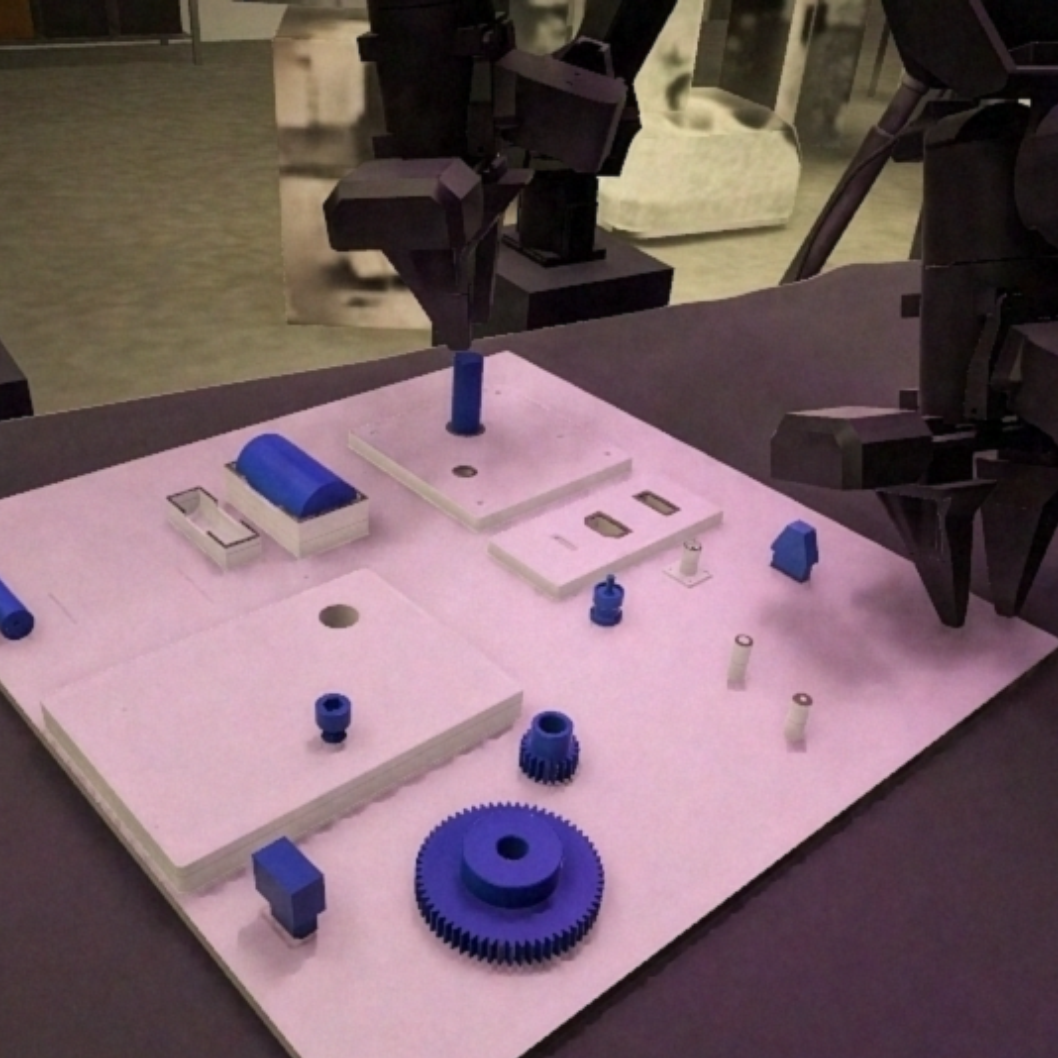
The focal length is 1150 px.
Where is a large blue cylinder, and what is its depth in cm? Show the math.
Location: (274, 452)
Edges: (276, 507), (311, 458)
Apparent span = sqrt((311 - 276)^2 + (507 - 458)^2) = 60 px
Physical span ≈ 2.9 cm
Depth = focal length * physical span / apparent span = 1150 * 2.9 / 60 = 55.6 cm
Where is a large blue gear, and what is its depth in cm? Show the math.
Location: (484, 870)
Edges: (414, 874), (601, 892)
Apparent span = sqrt((601 - 414)^2 + (892 - 874)^2) = 188 px
Physical span ≈ 6.1 cm
Depth = focal length * physical span / apparent span = 1150 * 6.1 / 188 = 37.3 cm
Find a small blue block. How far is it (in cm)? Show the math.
Location: (795, 563)
Edges: (784, 574), (808, 525)
Apparent span = sqrt((808 - 784)^2 + (574 - 525)^2) = 55 px
Physical span ≈ 2.7 cm
Depth = focal length * physical span / apparent span = 1150 * 2.7 / 55 = 56.5 cm
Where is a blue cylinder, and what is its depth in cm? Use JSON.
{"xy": [2, 617], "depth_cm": 46.3}
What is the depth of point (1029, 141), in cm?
42.3
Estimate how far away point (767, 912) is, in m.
0.39
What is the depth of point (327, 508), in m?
0.53
